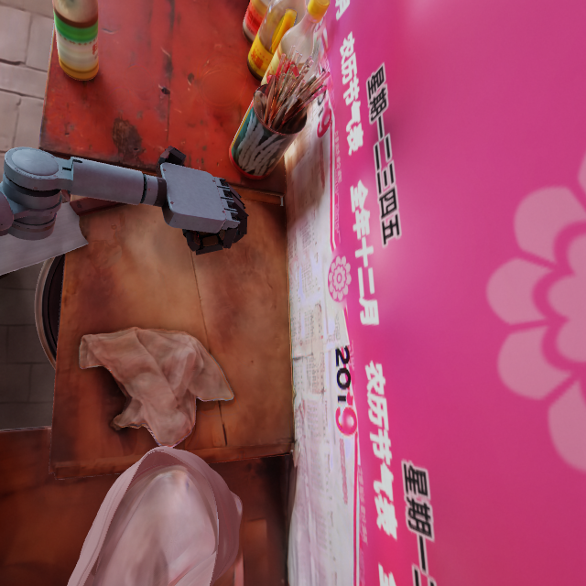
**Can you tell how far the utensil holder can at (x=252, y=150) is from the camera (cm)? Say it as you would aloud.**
seventy-four centimetres

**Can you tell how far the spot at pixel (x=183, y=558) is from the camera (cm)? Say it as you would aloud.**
forty-nine centimetres

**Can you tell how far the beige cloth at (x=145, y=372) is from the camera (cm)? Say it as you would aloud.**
sixty-three centimetres

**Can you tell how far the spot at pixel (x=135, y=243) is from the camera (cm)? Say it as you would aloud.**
seventy-one centimetres

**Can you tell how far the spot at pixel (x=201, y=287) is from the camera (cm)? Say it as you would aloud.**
seventy-four centimetres

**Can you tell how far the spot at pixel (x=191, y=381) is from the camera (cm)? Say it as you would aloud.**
sixty-eight centimetres

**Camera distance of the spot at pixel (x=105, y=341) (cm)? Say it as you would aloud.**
sixty-four centimetres

